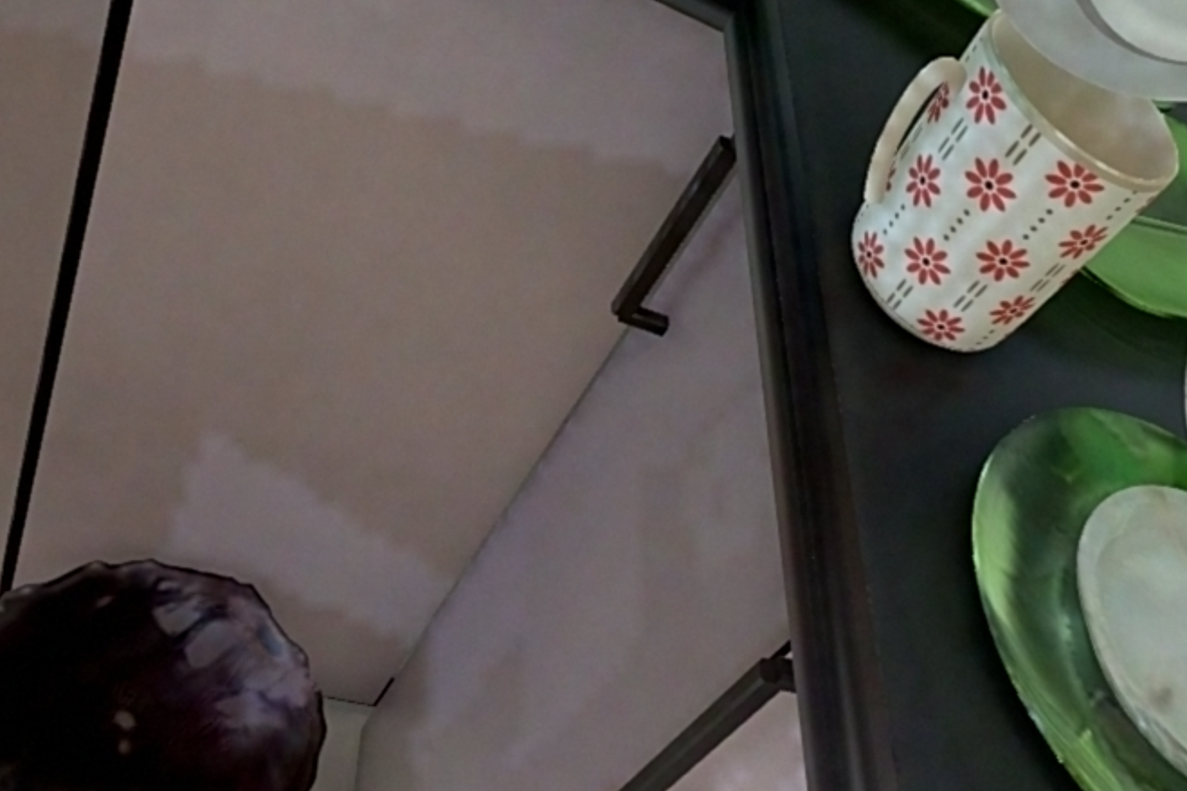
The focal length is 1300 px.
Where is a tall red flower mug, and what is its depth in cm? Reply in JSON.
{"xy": [1000, 127], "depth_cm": 41.4}
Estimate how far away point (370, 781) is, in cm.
108.8
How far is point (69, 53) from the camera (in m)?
0.609
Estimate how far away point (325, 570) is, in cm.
96.7
